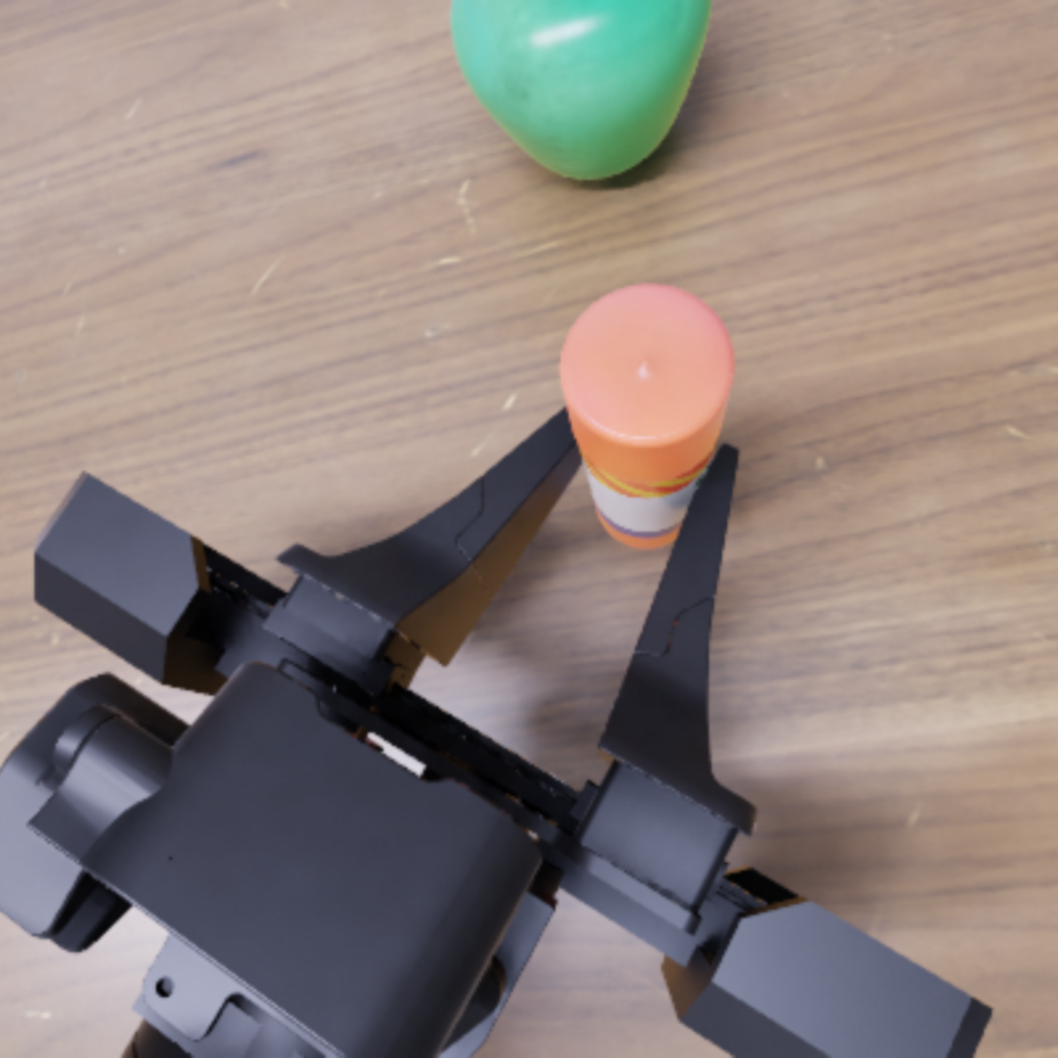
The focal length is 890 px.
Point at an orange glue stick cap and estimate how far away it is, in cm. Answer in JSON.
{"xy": [644, 432], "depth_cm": 13.7}
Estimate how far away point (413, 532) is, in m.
0.181
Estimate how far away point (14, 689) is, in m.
0.293
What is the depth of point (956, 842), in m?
0.237
